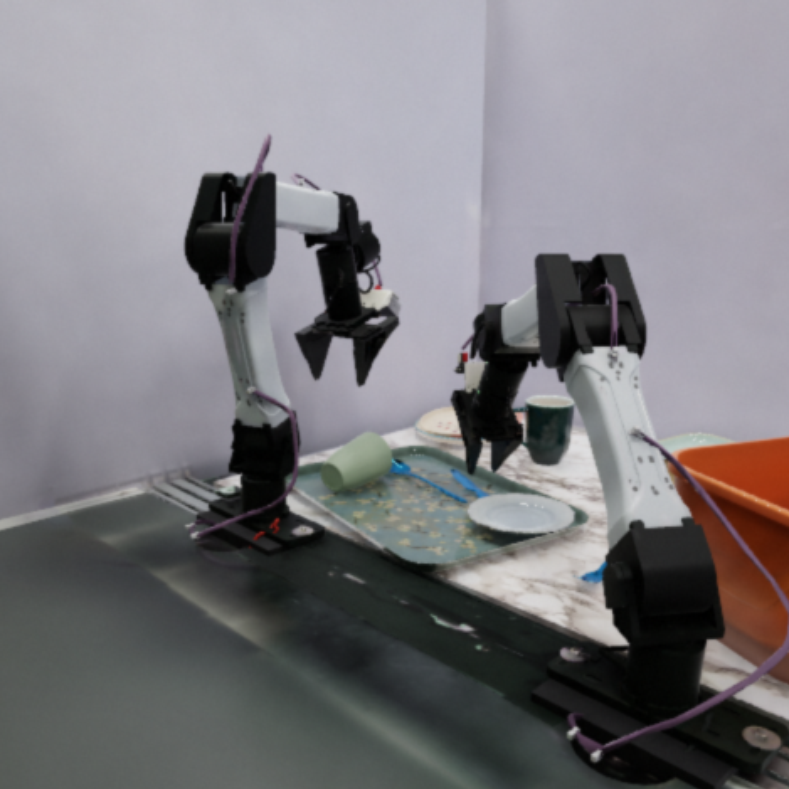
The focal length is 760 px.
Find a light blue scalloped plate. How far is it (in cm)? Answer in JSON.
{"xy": [529, 510], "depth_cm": 111.2}
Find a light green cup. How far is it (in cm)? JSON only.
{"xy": [377, 455], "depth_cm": 122.8}
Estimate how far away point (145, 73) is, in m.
1.129
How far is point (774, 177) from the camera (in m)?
1.242
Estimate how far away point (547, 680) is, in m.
0.715
